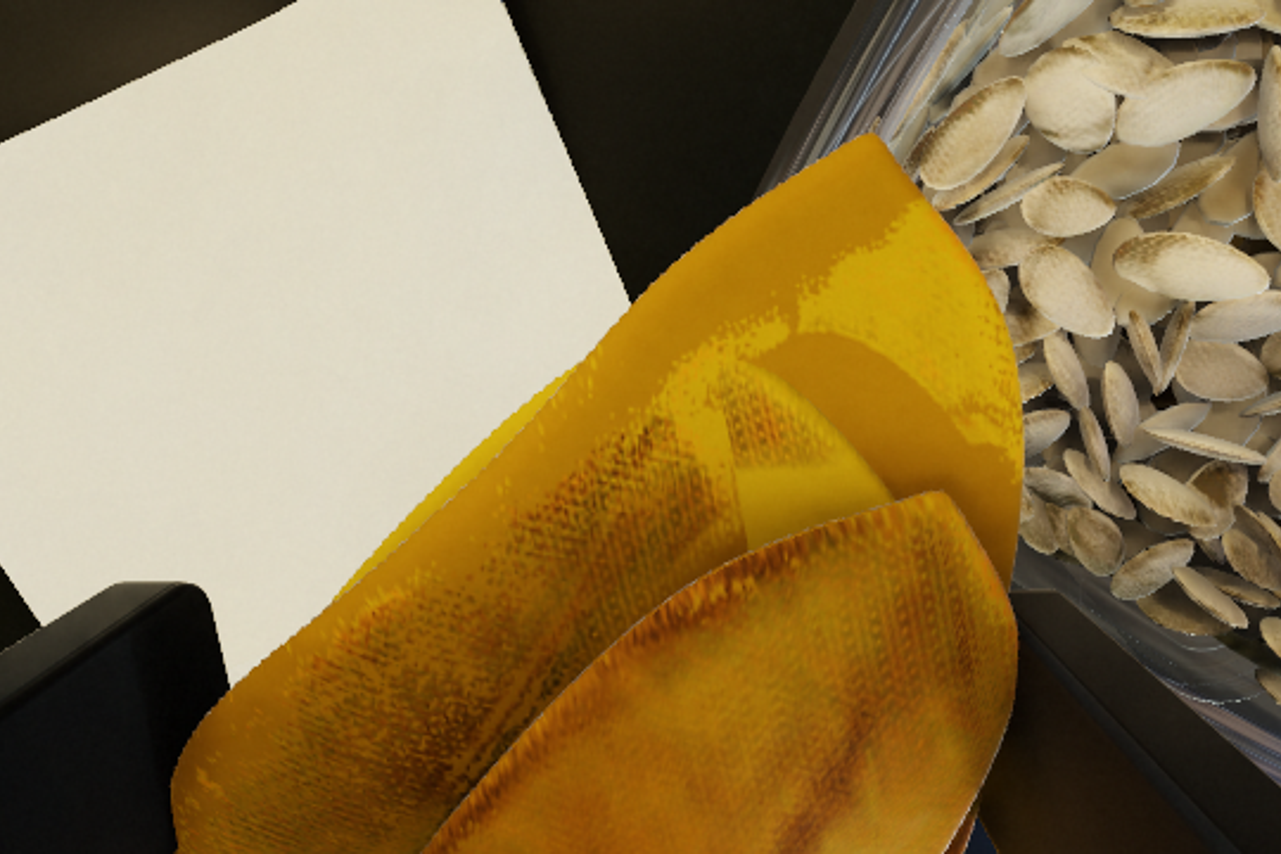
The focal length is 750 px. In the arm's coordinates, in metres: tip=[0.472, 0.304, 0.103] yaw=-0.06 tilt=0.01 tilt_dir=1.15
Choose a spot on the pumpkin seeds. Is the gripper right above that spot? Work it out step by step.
Pumpkin seeds: pixel (1168, 402)
Spot straight below the gripper: (625, 426)
Gap right in the picture: about 0.103 m
Gap up in the picture: about 0.011 m
Picture right, in the arm's axes = (cos(yaw), sin(yaw)) = (cos(-0.06), sin(-0.06)) = (0.998, -0.060)
Picture up, in the arm's axes = (-sin(yaw), cos(yaw)) = (0.060, 0.998)
Move = gap right * picture right + gap up * picture up = 0.103 * (0.998, -0.060) + 0.011 * (0.060, 0.998) = (0.103, 0.005) m
Goal = tip + move = (0.472, 0.304) + (0.103, 0.005) = (0.575, 0.309) m
Length of the move = sqrt(0.103^2 + 0.005^2) = 0.103 m
Lined up (within 0.02 m)? 0.103 >= 0.02, so no
